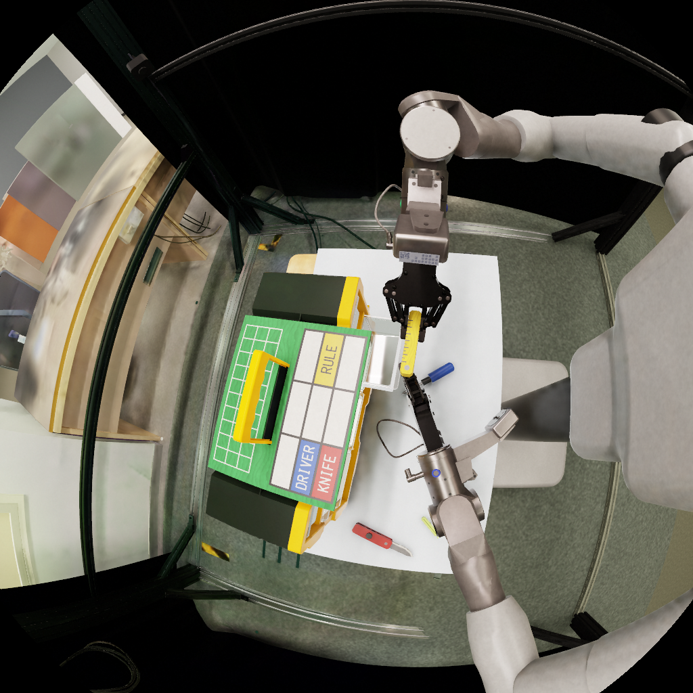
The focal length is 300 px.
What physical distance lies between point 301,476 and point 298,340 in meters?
0.177

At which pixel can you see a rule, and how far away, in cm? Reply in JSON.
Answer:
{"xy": [410, 357], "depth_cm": 38.5}

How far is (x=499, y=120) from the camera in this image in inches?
12.21

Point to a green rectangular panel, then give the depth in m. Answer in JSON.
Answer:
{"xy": [312, 347], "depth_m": 0.384}

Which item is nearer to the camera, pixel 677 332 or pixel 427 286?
pixel 677 332

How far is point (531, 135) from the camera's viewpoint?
30.0 centimetres

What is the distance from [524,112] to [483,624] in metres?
0.743

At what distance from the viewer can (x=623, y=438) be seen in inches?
7.93

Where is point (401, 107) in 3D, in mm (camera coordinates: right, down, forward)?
(65, -282, 264)

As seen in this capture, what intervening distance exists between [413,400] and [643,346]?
1.023ft

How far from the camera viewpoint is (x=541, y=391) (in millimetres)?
529

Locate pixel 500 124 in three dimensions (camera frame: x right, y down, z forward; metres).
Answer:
(0.211, -0.305, 0.286)

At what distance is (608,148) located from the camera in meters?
0.212

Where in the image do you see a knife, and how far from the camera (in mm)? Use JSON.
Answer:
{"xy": [360, 527], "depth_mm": 569}

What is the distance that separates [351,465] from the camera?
607 millimetres

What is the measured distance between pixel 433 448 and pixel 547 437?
0.967 ft

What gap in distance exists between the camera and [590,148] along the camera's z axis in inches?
9.74

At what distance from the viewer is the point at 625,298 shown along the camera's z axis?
21.2 centimetres

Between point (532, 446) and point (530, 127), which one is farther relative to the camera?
point (532, 446)

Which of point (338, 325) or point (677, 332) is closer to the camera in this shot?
point (677, 332)
